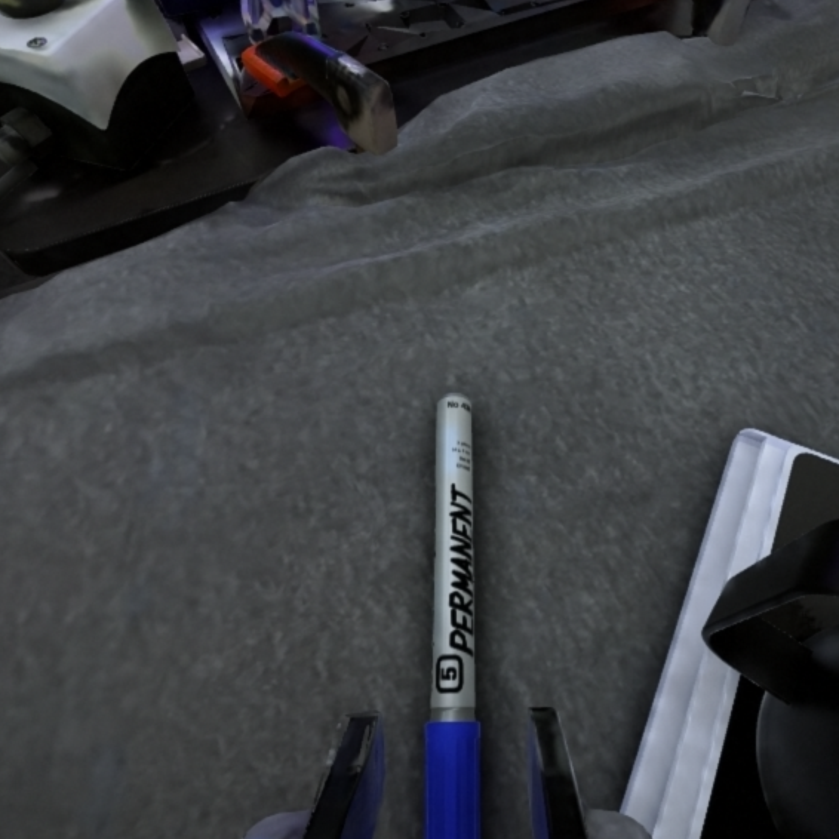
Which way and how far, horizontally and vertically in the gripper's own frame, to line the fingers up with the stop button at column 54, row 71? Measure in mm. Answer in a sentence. Aligning the claw with the stop button at column 54, row 71 in the tool frame takes 182 millimeters to the left and 218 millimeters up.
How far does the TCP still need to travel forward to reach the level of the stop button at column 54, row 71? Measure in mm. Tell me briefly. Still 152 millimeters.
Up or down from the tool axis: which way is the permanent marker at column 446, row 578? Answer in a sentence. In the tool frame, the vertical direction toward the permanent marker at column 446, row 578 is up.
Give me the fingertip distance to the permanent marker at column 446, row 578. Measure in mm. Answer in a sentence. Distance is 57 millimeters.
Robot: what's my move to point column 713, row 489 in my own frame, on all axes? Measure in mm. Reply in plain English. Estimate: 95 millimeters to the right, 44 millimeters up and 86 millimeters forward.
